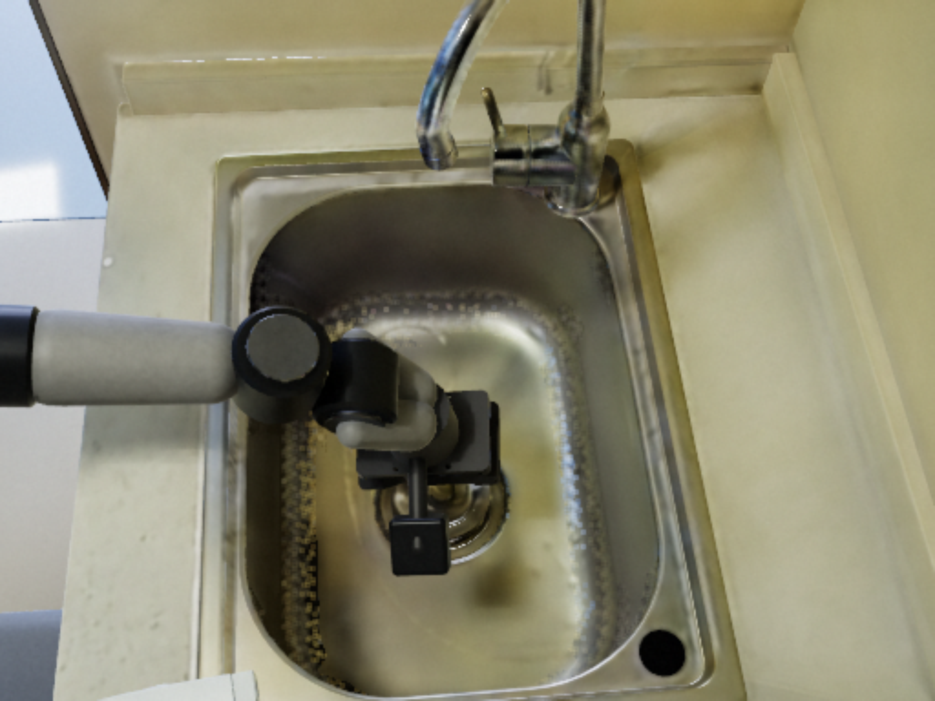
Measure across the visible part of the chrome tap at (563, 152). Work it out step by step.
Real size ≈ 5.9 cm
Endpoints: (529, 152), (605, 152)
Size in pixels = 605 − 529 = 76 px
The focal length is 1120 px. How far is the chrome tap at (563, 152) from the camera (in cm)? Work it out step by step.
Depth = focal length × real size ÷ size in pixels = 1120 × 5.9 ÷ 76 = 86.9 cm
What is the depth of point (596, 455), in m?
0.983
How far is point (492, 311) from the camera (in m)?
1.083
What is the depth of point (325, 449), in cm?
101.5
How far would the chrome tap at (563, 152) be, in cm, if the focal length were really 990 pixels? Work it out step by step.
Depth = focal length × real size ÷ size in pixels = 990 × 5.9 ÷ 76 = 76.9 cm
